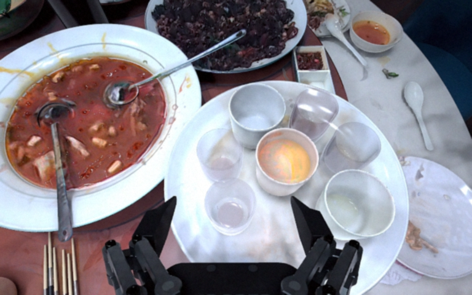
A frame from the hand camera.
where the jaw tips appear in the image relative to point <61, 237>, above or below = Above.
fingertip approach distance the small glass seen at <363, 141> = 4.8 inches.
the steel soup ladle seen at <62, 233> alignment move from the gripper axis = 8.3 inches left; 3.7 inches down.
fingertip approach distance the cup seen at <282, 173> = 3.5 inches.
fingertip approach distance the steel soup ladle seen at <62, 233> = 2.8 inches.
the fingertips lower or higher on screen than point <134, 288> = Higher.
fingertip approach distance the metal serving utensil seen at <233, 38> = 11.1 inches.
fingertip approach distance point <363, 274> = 1.3 inches.
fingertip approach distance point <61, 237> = 2.7 inches.
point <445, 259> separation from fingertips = 16.7 inches.
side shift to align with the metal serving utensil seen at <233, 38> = 0.1 inches left.
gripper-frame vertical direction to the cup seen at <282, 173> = Down.
